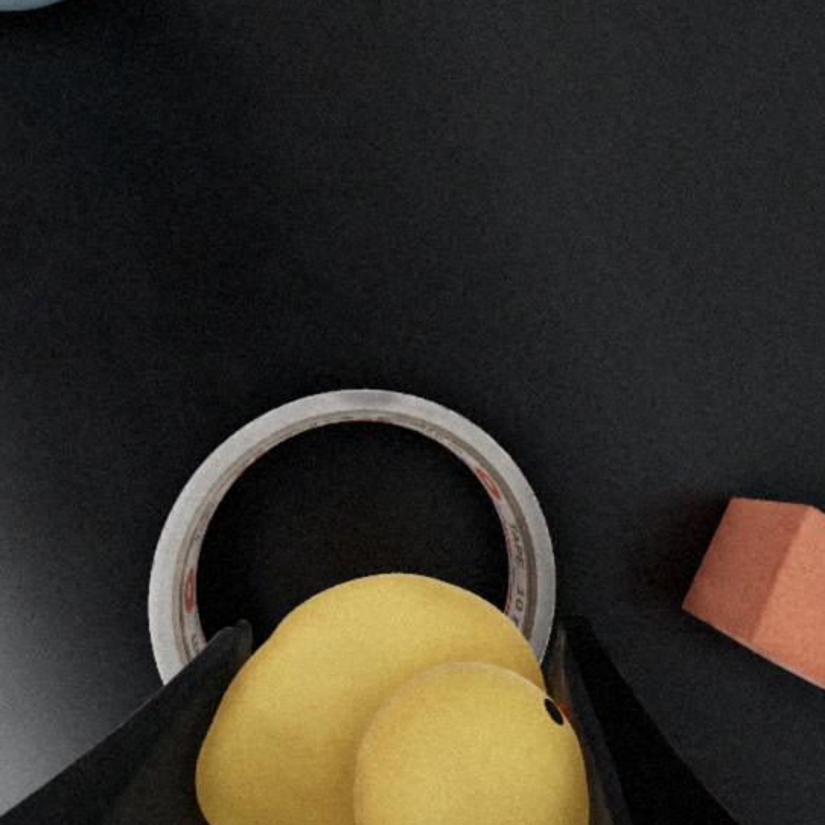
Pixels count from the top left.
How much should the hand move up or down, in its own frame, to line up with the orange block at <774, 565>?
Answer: It's 1.1 cm down.
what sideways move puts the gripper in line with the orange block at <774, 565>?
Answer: 8.2 cm to the right, roughly.
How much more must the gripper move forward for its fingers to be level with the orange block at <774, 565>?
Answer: 4.7 cm more.
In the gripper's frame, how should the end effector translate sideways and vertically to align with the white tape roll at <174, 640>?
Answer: Shift 5.0 cm to the left and 1.5 cm down.
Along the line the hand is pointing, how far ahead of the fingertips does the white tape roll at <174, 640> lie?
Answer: That'd be 2.7 cm.
